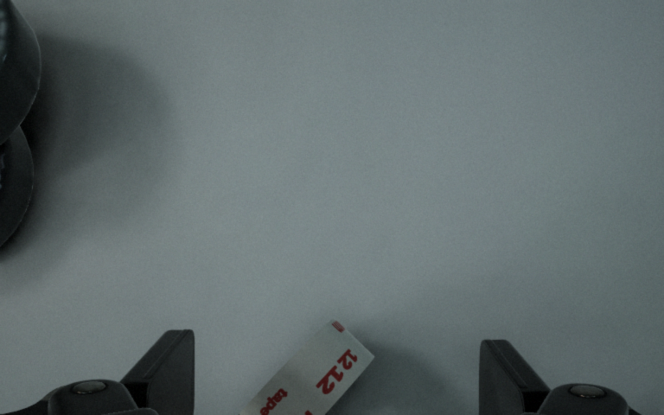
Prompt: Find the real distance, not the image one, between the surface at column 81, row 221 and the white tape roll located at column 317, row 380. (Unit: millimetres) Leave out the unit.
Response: 107

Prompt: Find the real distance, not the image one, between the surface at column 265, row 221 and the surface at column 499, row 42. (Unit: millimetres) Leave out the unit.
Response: 103

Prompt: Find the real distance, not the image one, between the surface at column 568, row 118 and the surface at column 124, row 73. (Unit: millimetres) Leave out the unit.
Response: 155

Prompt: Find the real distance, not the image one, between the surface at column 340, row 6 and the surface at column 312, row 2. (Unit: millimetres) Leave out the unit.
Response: 10

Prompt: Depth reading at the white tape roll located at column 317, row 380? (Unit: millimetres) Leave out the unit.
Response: 164

